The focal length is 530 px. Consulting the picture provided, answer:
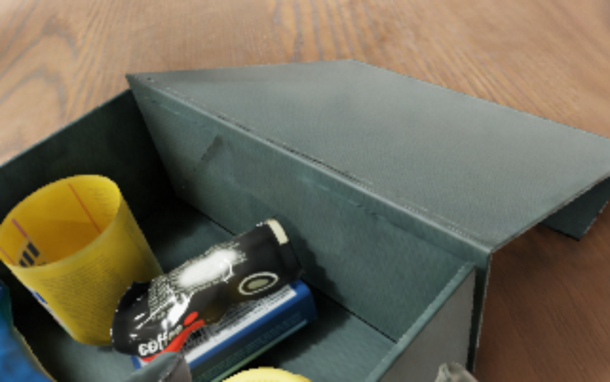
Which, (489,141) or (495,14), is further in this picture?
(495,14)

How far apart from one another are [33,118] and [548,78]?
0.378 meters

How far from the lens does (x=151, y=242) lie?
29.4cm

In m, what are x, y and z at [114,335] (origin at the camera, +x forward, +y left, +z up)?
(0.205, 0.074, -0.056)

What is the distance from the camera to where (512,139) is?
0.262m

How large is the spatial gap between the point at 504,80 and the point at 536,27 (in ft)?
0.243

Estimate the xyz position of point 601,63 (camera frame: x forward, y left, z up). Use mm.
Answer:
(350, -193, 82)

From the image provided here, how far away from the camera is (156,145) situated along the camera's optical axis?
0.292 metres

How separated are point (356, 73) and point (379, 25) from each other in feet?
0.346

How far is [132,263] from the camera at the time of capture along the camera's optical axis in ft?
0.753

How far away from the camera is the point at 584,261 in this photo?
242 millimetres

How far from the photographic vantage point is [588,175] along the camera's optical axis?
8.97 inches

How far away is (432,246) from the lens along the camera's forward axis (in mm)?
168

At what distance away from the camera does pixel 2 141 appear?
40.4 cm

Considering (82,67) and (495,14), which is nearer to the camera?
(495,14)

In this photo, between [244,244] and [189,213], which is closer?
[244,244]

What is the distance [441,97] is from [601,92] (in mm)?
99
